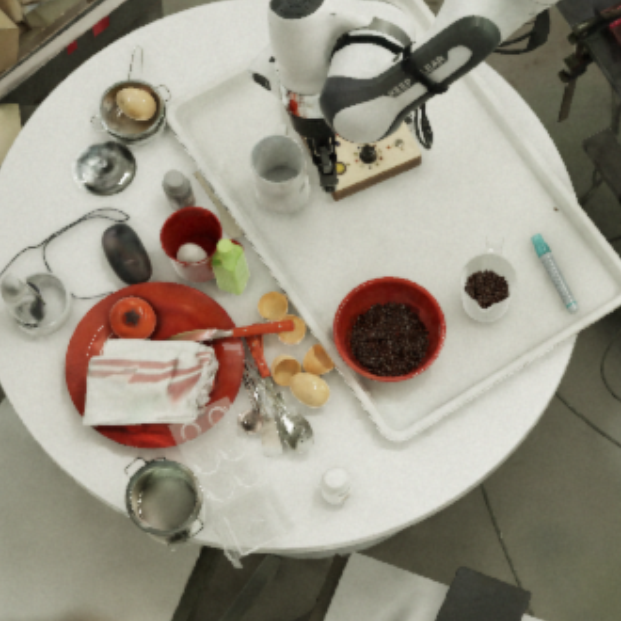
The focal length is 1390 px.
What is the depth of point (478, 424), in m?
2.047
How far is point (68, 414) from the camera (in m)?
2.023
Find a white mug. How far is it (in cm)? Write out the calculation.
Pixel: (279, 185)
Edges: (272, 135), (288, 214)
Size in the image = √((288 - 272)² + (214 - 135)²) = 81 px
Actual size ≈ 11.8 cm
Depth = focal length × actual size / size in the image = 1390 × 11.8 / 81 = 202.5 cm
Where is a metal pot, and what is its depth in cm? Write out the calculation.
Pixel: (159, 503)
Edges: (124, 498), (202, 498)
Size in the image = 202 - 124 = 78 px
Actual size ≈ 10.6 cm
Depth = focal length × actual size / size in the image = 1390 × 10.6 / 78 = 188.9 cm
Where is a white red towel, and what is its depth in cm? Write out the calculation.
Pixel: (140, 386)
Edges: (86, 386), (202, 386)
Size in the image = 202 - 86 = 116 px
Actual size ≈ 16.3 cm
Depth = focal length × actual size / size in the image = 1390 × 16.3 / 116 = 195.3 cm
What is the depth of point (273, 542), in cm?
198.4
